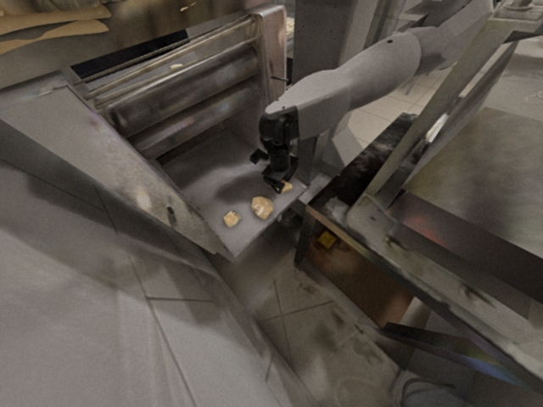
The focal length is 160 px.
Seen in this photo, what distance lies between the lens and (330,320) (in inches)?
35.26

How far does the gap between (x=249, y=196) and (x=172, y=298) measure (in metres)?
0.347

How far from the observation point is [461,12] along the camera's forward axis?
0.309 metres

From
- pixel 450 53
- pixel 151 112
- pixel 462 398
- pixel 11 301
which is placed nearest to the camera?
pixel 11 301

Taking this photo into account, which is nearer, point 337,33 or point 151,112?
point 151,112

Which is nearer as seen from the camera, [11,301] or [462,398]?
[11,301]

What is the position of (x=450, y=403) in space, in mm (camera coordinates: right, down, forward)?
(571, 639, 521)

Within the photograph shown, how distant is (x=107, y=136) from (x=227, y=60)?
261 mm

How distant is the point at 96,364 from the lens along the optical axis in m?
0.177

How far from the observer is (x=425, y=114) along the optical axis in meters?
0.234

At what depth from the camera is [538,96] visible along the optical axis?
147 millimetres

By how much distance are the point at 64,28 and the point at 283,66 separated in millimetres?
371

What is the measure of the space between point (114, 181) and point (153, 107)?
15.0 centimetres

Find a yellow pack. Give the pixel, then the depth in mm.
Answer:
[329, 239], 803 mm

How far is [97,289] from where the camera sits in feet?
0.803

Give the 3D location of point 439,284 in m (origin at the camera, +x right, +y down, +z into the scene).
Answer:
(0.318, 0.153, 0.307)

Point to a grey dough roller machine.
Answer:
(203, 93)

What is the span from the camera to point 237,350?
0.480m

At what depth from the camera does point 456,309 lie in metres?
0.303
